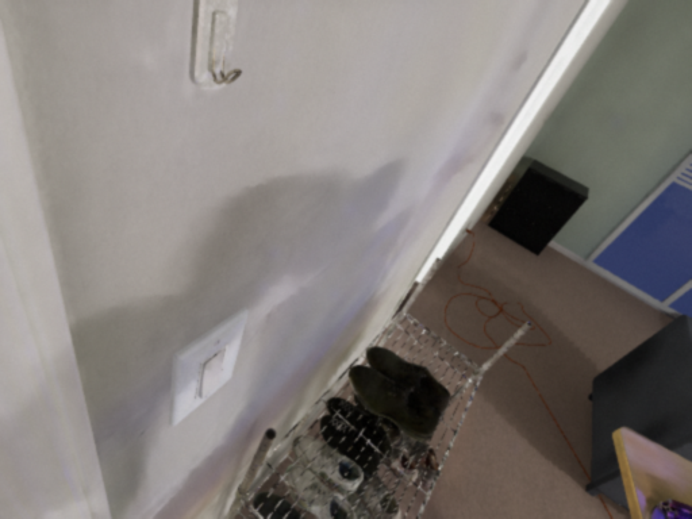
<question>Guess how far the wire shelf rack at (248, 479) is from the lens. Report lengths in cm.</question>
<answer>80.2 cm.</answer>
<question>Compared with the light switch rocker at (214, 371), is the dark shoe at (412, 423) farther from the camera? Answer yes or no.</question>
<answer>Yes.</answer>
<question>the depth at point (419, 449) in cm?</question>
<answer>163.2 cm.</answer>
<question>How far do you reckon the dark shoe at (412, 423) is from point (419, 414) in cm?</question>
<answer>6.6 cm.</answer>
<question>Checking: how far is point (284, 508) from my camera right now in cm?</question>
<answer>118.3 cm.</answer>
<question>Point (419, 414) — depth in cm?</question>
<answer>114.9 cm.</answer>
<question>Quick one: depth of point (579, 12) in cm?</question>
<answer>101.6 cm.</answer>
